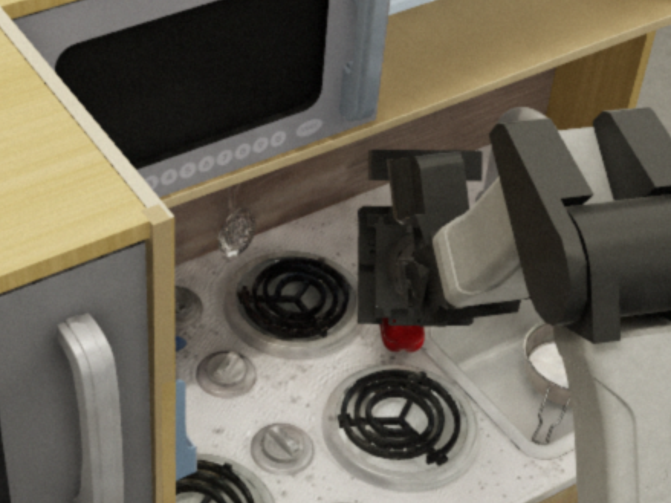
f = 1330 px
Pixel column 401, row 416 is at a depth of 1166 mm.
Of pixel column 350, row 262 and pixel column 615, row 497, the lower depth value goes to pixel column 615, row 497.
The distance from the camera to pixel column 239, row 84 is 986 mm.
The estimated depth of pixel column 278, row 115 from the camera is 1027 mm.
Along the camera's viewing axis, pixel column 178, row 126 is 975 mm out.
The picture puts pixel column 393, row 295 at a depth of 1139 mm.
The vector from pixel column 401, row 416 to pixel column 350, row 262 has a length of 206 mm.
